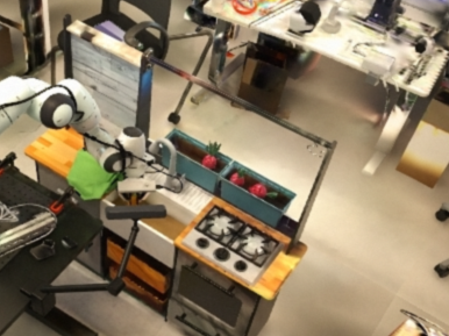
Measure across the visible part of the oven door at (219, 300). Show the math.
True size ≈ 33.2 cm
Edges: (174, 274), (250, 318)
Size in the image = sqrt((250 - 174)^2 + (318 - 274)^2) = 88 px
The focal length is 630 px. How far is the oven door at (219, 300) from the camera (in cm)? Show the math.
Distance = focal length * true size / size in the image = 630 * 33.2 / 88 = 237.7 cm
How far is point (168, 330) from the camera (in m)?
2.66
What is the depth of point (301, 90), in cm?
373.8
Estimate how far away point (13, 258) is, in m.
1.97
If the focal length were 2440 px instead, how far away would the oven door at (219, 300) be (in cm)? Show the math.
Distance = focal length * true size / size in the image = 2440 * 33.2 / 88 = 920.5 cm
